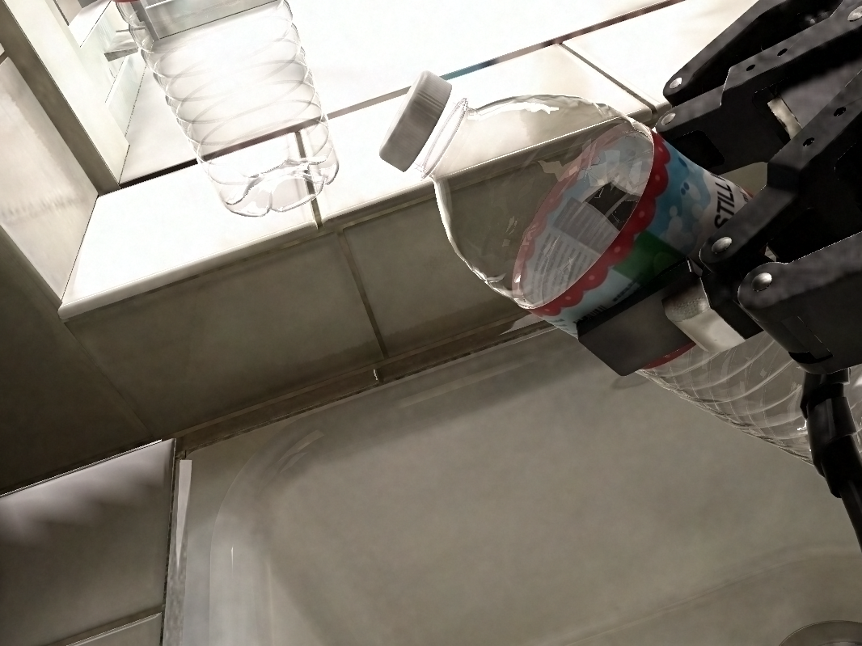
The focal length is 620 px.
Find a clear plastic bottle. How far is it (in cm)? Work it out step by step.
Position in the image: (280, 135)
Opposite edges: (175, 119), (304, 50)
Apparent size = √((304 - 175)² + (119 - 50)²) = 146 px
Physical size ≈ 6.1 cm
Depth = focal length · physical size / apparent size = 620 · 6.1 / 146 = 25.9 cm
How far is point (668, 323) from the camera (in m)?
0.17
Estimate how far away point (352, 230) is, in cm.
27.5
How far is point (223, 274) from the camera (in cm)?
27.3
